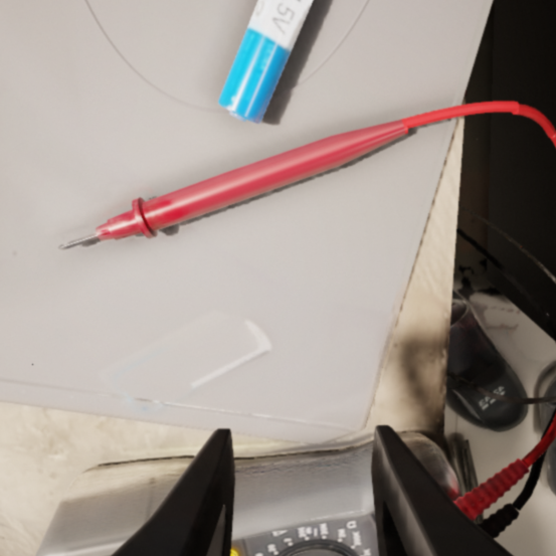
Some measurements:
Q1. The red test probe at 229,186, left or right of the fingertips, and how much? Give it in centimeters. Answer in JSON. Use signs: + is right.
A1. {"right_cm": -2.1}

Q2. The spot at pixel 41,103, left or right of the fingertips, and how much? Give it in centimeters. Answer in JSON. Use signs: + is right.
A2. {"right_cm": -7.7}

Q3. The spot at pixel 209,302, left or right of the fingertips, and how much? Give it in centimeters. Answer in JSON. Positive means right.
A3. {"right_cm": -3.2}

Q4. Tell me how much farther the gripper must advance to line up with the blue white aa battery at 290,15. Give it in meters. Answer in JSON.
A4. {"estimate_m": 0.087}

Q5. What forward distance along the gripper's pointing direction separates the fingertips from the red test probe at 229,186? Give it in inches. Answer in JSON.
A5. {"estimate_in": 3.2}

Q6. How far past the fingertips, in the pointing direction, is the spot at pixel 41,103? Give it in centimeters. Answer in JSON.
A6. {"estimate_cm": 9.5}

